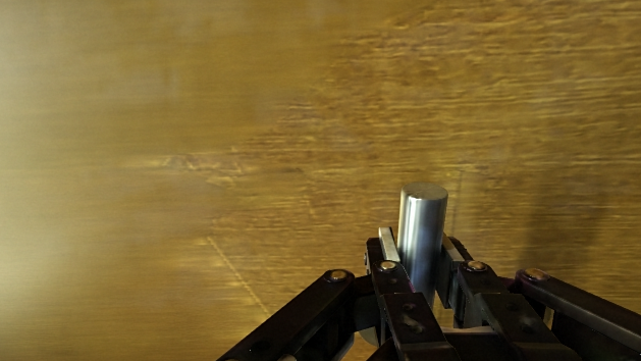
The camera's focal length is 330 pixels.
In the actual world, the point at x=630, y=279 is how far from the point at x=486, y=306?
a) 8.8 cm b) 4.2 cm c) 18.6 cm
c) 18.6 cm
In the actual world, the point at x=612, y=8 is how far from the point at x=469, y=267?
a) 6.7 cm b) 3.2 cm c) 28.5 cm d) 13.8 cm
d) 13.8 cm
In the actual world, the point at x=210, y=83 is how far from the point at x=572, y=90?
a) 3.1 cm b) 10.0 cm c) 18.0 cm d) 5.5 cm
c) 18.0 cm
From where the camera stands, is the point at x=572, y=90 or the point at x=630, y=279 closer?
a) the point at x=630, y=279 b) the point at x=572, y=90
b) the point at x=572, y=90
Seen from the camera, which is farther off, the point at x=469, y=267 or the point at x=376, y=72?
a) the point at x=376, y=72 b) the point at x=469, y=267
a) the point at x=376, y=72
Okay, the point at x=486, y=306 versus the point at x=210, y=83: which one's closer to the camera?
a) the point at x=210, y=83 b) the point at x=486, y=306
b) the point at x=486, y=306
